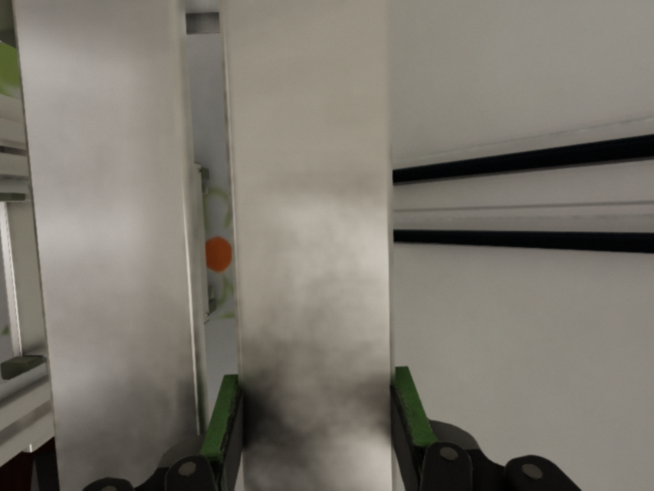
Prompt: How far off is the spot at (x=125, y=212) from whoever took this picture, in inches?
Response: It's 5.2 in away.

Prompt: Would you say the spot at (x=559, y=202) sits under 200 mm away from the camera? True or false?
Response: False.

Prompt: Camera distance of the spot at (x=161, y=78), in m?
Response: Approximately 0.128 m.

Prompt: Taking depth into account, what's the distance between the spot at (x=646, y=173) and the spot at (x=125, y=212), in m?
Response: Looks like 0.311 m.

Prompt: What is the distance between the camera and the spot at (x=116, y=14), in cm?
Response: Somewhere near 12.5 cm.

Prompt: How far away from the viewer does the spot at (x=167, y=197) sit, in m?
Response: I'd estimate 0.131 m.

